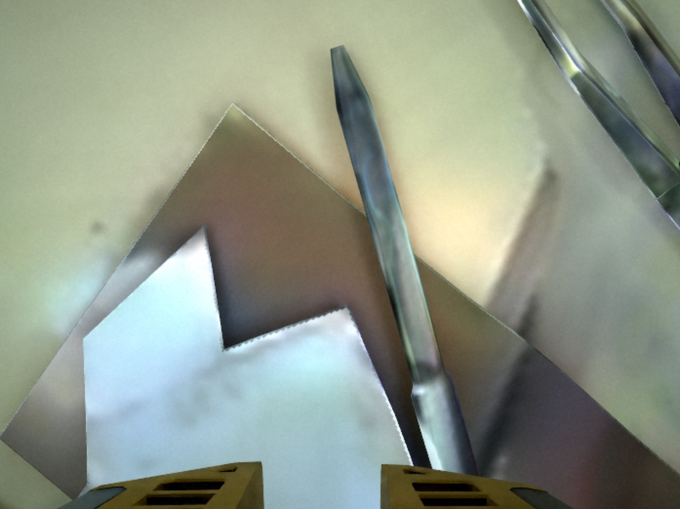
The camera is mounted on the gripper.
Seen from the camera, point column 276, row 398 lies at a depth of 16.4 centimetres.
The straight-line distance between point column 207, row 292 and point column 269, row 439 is 3.8 centimetres.
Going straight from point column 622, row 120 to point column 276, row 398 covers 9.8 centimetres.
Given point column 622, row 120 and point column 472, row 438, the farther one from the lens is point column 472, row 438.
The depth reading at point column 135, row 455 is 16.3 centimetres.
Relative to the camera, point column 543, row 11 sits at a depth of 14.3 centimetres.
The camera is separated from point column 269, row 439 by 16.6 centimetres.
